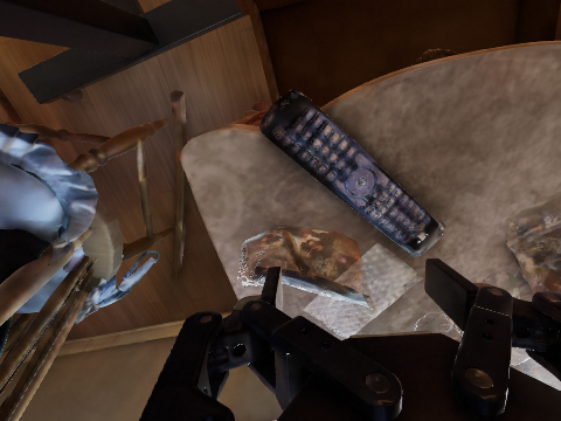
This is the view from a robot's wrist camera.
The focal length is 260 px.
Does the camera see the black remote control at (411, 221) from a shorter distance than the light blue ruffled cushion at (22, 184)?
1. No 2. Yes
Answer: 2
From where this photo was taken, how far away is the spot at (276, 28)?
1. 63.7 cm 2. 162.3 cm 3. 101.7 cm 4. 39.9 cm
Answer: 4
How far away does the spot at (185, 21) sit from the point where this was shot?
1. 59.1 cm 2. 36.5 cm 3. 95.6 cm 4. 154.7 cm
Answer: 1
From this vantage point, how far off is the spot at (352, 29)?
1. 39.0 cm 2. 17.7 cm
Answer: 1
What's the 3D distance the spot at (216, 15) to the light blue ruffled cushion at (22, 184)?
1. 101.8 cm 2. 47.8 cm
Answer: 2
